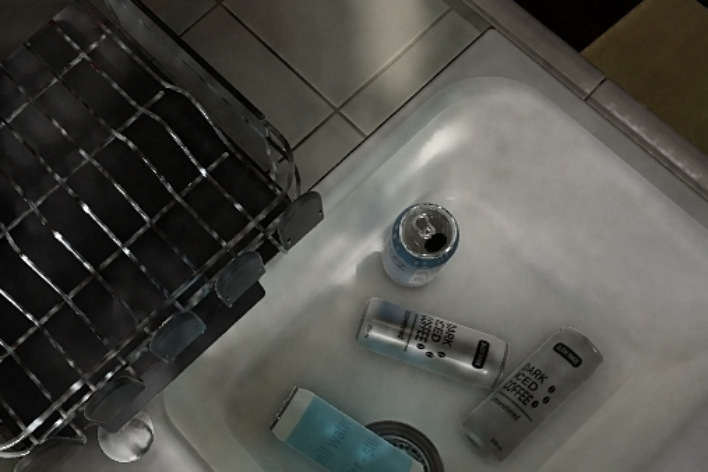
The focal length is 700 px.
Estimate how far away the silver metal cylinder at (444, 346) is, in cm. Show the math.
Actual size: about 15.5 cm
Edges: (360, 319), (505, 367)
Size in the image = sqrt((505 - 360)^2 + (367 - 319)^2) = 153 px
Depth = focal length * actual size / size in the image = 700 * 15.5 / 153 = 70.9 cm
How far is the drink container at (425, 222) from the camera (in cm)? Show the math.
Actual size: about 6.3 cm
Edges: (391, 230), (449, 259)
Size in the image = sqrt((449 - 391)^2 + (259 - 230)^2) = 65 px
Depth = focal length * actual size / size in the image = 700 * 6.3 / 65 = 67.8 cm
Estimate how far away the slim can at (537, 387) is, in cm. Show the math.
Actual size: about 16.0 cm
Edges: (475, 448), (589, 338)
Size in the image = sqrt((589 - 475)^2 + (448 - 338)^2) = 158 px
Depth = focal length * actual size / size in the image = 700 * 16.0 / 158 = 70.9 cm
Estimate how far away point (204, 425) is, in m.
0.69
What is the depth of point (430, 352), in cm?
72.4
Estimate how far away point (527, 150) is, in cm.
67.0
